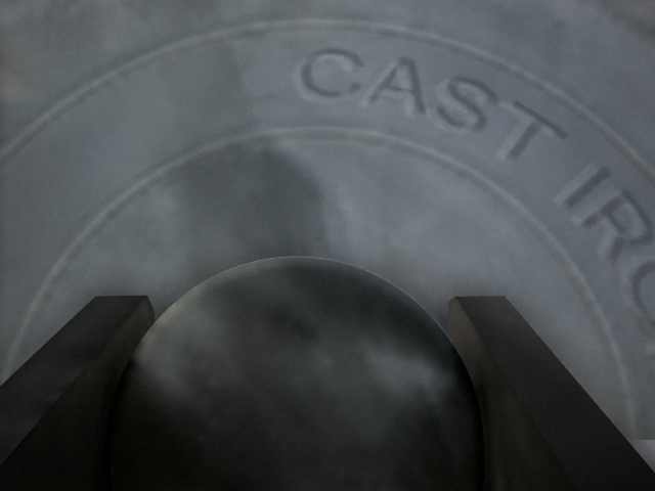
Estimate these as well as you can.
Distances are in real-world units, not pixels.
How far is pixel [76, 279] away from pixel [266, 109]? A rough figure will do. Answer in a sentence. The estimated distance from pixel [266, 109] to pixel [76, 279] is 0.05 m.
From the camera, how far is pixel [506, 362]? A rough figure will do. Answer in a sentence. Pixel [506, 362] sits 0.05 m from the camera.
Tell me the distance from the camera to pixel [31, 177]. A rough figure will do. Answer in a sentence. The depth at pixel [31, 177] is 0.11 m.
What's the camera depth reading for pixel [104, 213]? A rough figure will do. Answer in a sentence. The distance from the camera to pixel [104, 213] is 0.10 m.
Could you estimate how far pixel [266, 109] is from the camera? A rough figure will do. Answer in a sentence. Relative to the camera, pixel [266, 109] sits at a depth of 0.11 m.
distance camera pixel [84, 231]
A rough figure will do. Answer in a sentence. The distance from the camera to pixel [84, 231] comes out to 0.10 m.
